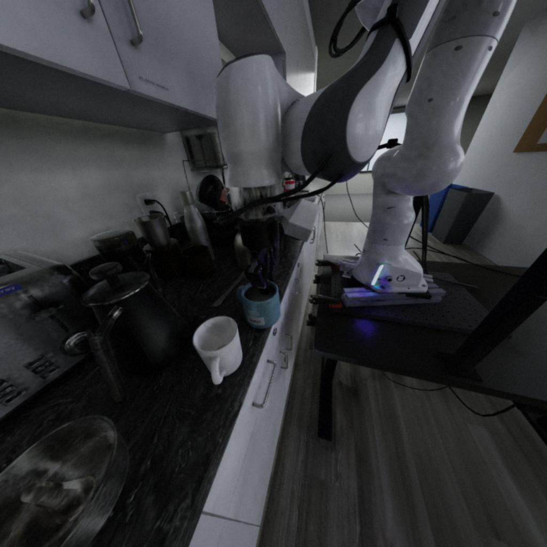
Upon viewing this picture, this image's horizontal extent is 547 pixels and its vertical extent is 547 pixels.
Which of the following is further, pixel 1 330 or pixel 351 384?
pixel 351 384

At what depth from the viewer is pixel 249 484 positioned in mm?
419

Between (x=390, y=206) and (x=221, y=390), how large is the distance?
0.605 m

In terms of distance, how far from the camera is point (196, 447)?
0.228 m

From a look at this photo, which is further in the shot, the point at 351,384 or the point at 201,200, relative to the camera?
the point at 351,384

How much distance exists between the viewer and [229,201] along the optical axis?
33.0cm

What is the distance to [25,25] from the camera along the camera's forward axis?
21.8cm

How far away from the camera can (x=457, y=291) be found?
0.588 meters

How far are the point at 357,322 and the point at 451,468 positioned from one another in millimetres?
936

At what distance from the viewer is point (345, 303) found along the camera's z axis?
0.562 m

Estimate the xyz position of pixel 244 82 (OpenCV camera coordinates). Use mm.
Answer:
(-32, -210, 185)

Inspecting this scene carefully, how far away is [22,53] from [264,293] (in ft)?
1.592

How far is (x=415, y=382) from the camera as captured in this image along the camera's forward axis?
105.5cm

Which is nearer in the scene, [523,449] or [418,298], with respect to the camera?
[418,298]

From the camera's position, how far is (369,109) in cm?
17.0

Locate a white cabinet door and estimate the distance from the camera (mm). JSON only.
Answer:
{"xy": [252, 503], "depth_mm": 469}

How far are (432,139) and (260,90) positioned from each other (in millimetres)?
367

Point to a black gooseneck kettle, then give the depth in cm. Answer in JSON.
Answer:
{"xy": [146, 330], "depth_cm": 29.3}

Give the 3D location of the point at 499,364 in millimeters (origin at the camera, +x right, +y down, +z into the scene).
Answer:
(534, 214, 398)
